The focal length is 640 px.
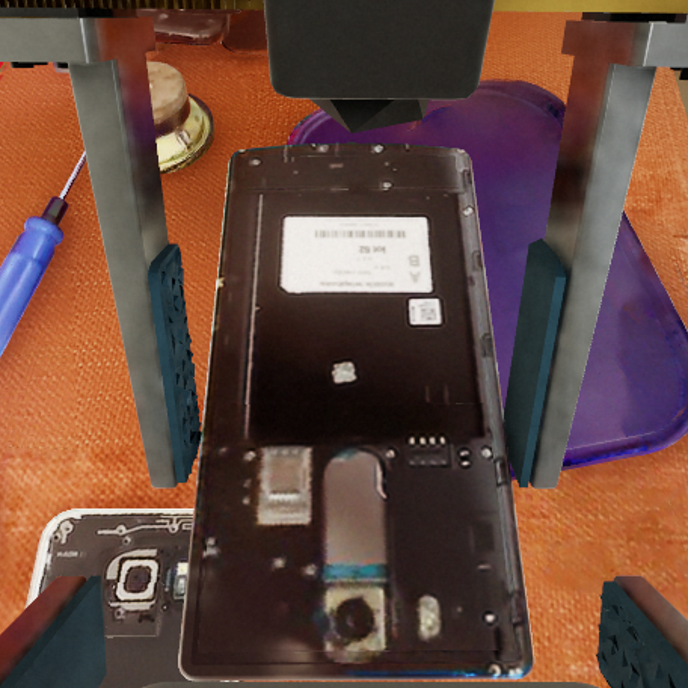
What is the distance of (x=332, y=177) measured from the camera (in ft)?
0.649

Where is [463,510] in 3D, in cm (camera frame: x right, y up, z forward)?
(2.8, -3.9, 15.0)

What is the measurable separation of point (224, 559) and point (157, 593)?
76 millimetres

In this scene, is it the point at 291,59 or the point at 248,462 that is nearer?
the point at 291,59

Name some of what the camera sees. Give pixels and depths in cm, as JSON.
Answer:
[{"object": "black phone", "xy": [297, 504], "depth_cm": 15.1}]

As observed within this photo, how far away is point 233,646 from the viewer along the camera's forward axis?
137 mm

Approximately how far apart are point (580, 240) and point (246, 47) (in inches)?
10.99

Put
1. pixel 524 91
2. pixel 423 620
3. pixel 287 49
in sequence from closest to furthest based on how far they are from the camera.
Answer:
1. pixel 287 49
2. pixel 423 620
3. pixel 524 91

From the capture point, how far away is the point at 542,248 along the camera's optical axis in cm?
13.6

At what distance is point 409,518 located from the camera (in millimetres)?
149

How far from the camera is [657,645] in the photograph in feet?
0.330

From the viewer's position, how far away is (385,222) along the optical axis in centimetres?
19.1

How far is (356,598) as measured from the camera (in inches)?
5.55

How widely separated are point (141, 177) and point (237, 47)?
0.258m

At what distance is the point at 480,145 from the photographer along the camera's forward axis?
1.025 feet

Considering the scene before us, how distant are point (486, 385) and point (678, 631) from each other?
0.244 ft

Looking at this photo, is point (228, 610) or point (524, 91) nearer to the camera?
point (228, 610)

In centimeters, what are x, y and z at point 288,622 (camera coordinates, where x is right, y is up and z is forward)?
(-1.2, -6.1, 13.9)
